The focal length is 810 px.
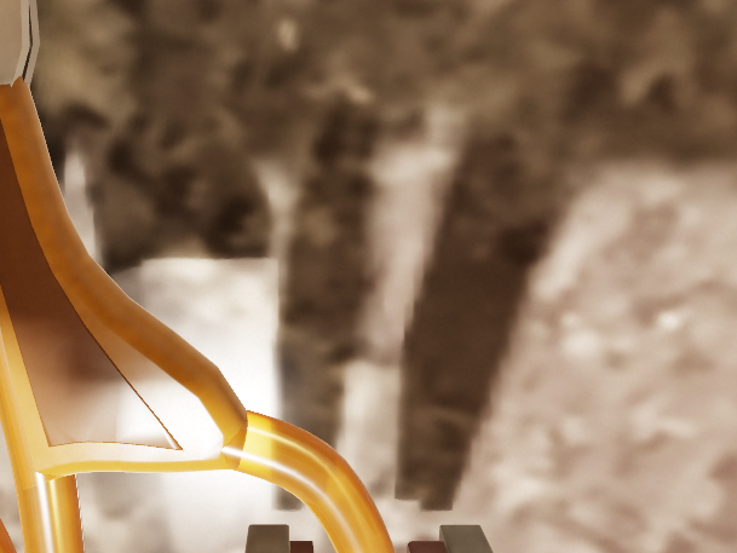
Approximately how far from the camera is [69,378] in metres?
0.06

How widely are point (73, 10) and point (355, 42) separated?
0.03 meters

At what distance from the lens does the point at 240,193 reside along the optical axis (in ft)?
0.27

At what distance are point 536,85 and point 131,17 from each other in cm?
4.0

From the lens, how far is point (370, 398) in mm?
90

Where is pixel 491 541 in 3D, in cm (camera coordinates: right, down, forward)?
(1.4, 3.0, 9.6)

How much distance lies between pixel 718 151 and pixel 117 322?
0.06m

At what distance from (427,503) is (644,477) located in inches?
0.96

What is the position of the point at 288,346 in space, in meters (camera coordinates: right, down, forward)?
(-0.009, 0.008, 0.087)

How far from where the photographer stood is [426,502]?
94 millimetres

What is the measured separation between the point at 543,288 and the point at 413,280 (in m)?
0.01

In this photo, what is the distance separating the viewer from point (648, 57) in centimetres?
8.3

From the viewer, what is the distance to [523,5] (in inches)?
3.16

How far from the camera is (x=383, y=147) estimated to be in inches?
3.25

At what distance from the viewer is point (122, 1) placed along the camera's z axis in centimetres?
7.6

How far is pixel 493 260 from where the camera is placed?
3.42 inches

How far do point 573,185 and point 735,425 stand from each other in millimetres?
33

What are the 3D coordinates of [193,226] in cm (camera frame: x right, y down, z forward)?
(-1.8, -0.5, 8.3)
